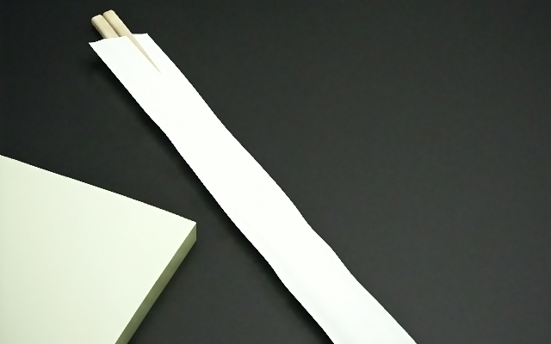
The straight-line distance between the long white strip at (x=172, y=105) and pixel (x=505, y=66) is 11.6 cm.
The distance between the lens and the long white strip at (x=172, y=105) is 68.9 cm.
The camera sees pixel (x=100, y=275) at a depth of 63.6 cm.
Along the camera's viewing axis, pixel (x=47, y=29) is 72.3 cm out.
